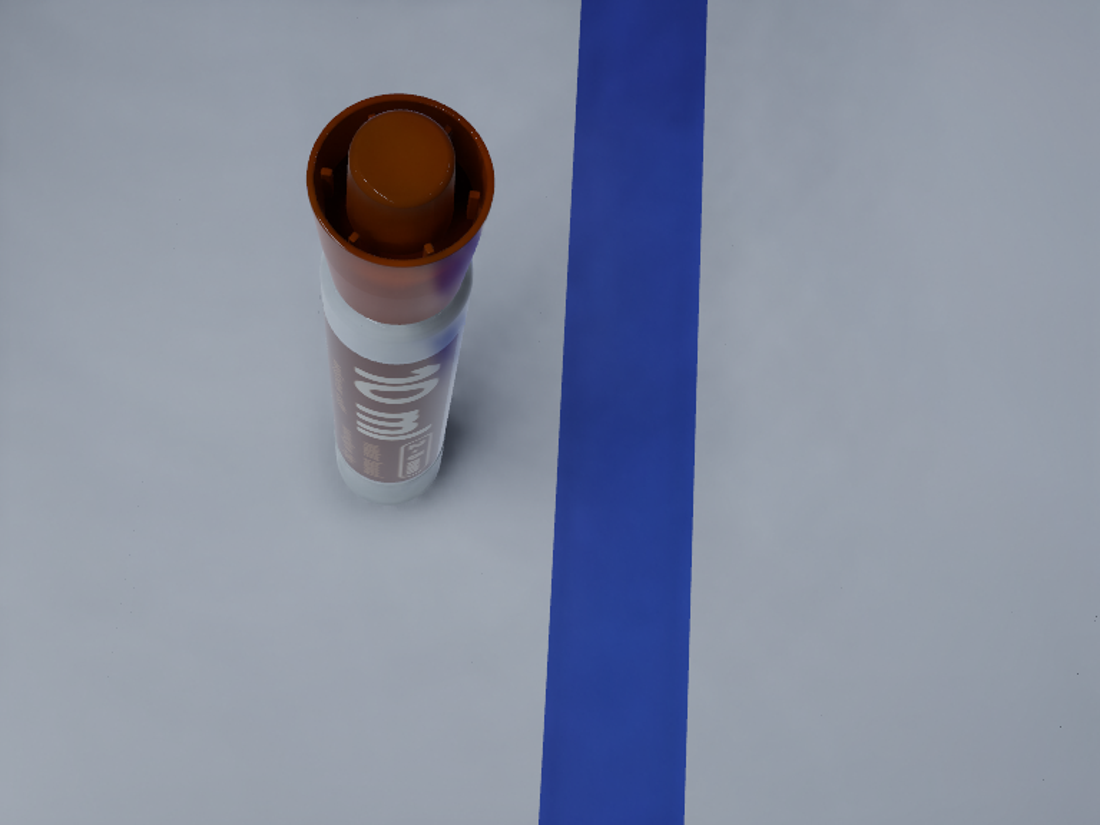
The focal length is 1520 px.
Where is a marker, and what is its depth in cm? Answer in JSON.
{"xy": [388, 450], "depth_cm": 21.8}
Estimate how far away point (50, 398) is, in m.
0.25
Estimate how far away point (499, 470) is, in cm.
25.9
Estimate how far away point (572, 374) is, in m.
0.27
